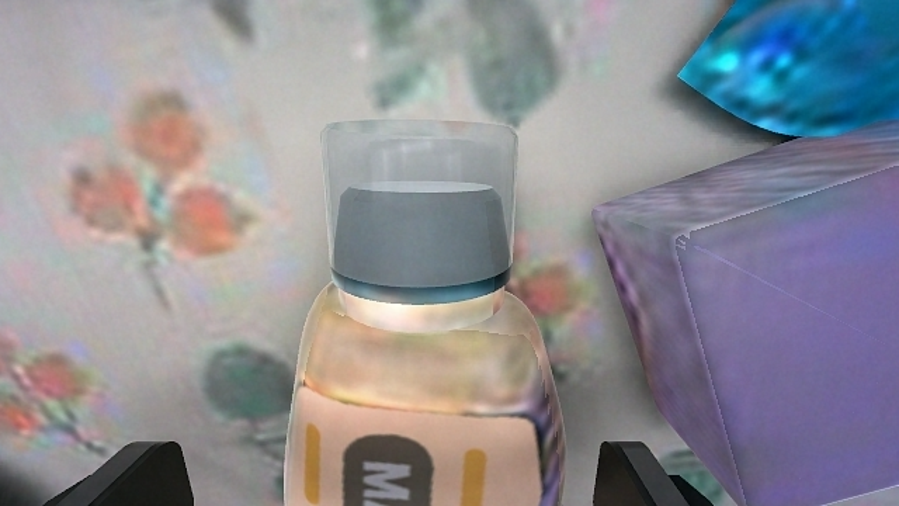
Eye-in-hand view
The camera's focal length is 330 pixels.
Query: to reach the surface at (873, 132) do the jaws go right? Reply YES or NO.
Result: YES
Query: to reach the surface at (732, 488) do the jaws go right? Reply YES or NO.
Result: YES
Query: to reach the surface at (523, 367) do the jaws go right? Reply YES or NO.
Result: YES
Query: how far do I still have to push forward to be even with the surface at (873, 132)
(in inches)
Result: roughly 0.9 inches
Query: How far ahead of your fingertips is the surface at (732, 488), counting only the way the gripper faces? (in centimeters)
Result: roughly 0.6 centimeters
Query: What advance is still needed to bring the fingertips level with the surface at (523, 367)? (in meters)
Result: roughly 0.006 meters
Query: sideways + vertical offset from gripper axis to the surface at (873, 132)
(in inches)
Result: right by 4.4 inches, up by 2.7 inches
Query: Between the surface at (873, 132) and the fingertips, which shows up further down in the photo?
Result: the fingertips
